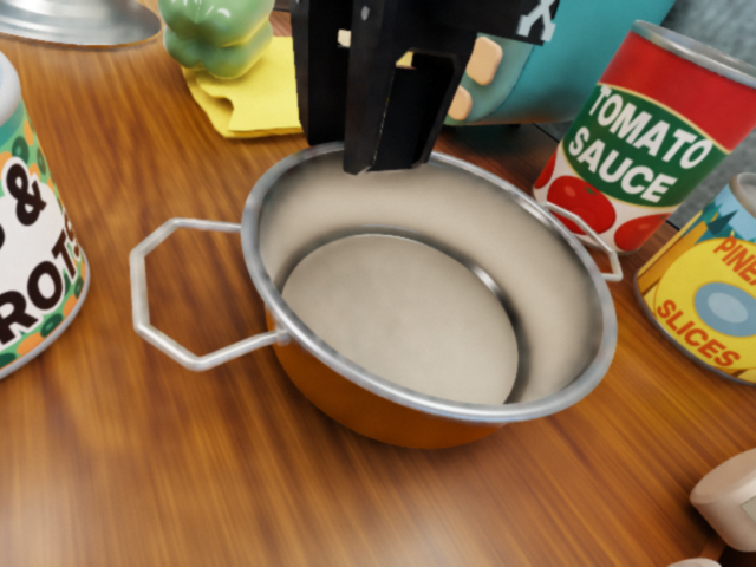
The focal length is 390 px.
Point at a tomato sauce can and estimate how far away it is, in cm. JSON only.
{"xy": [657, 154], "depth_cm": 15.8}
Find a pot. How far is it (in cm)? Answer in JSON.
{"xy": [466, 317], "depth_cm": 13.4}
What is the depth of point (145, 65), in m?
0.19
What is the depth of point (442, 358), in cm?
11.9
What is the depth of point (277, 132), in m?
0.18
